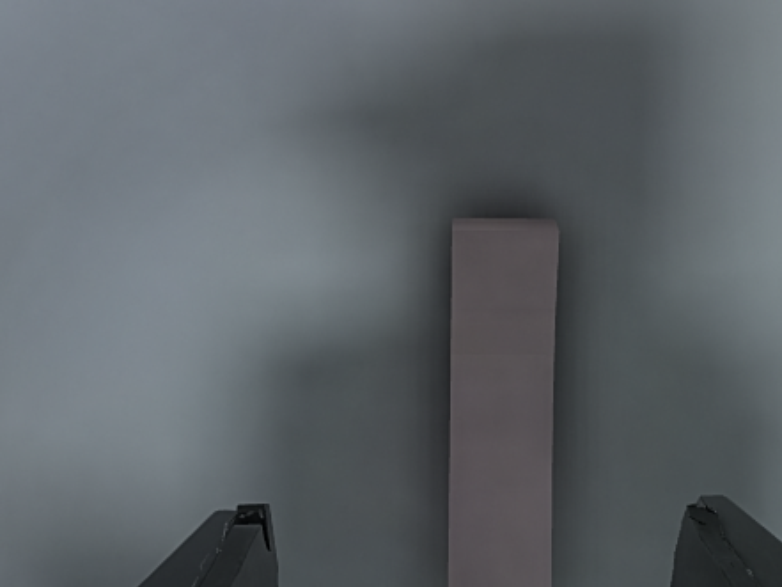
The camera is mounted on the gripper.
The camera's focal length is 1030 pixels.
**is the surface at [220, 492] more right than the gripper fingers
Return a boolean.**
False

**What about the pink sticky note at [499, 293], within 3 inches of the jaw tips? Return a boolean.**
False

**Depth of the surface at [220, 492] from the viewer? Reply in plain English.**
8.7 inches from the camera.

